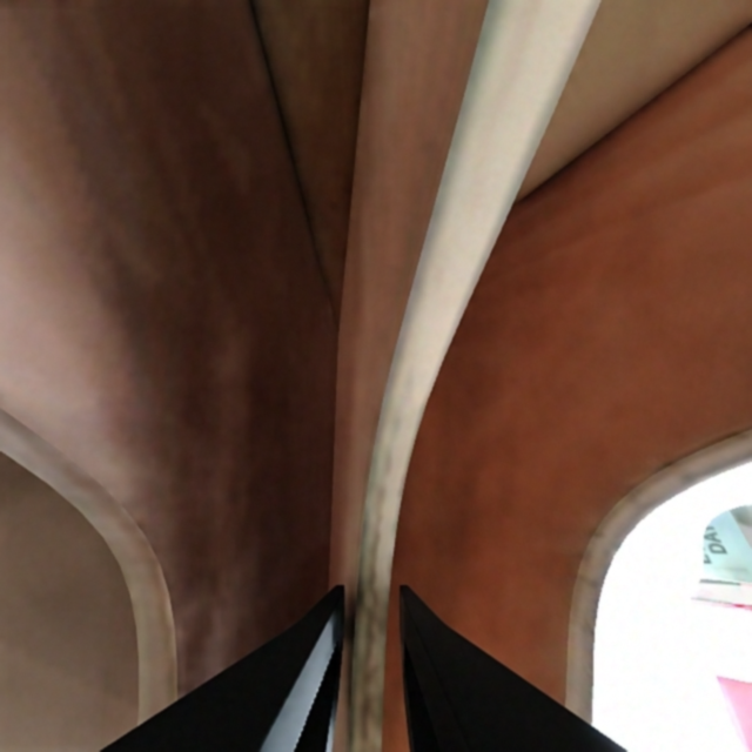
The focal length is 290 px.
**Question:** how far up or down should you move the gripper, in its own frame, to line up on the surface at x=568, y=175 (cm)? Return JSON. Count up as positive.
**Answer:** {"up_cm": 22.1}

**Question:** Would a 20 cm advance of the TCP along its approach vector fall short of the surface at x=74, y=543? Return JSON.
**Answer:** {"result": false}

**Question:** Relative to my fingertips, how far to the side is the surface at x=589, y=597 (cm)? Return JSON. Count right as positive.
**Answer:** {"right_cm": 9.9}

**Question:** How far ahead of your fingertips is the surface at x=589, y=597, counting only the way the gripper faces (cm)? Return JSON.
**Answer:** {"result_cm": 3.7}

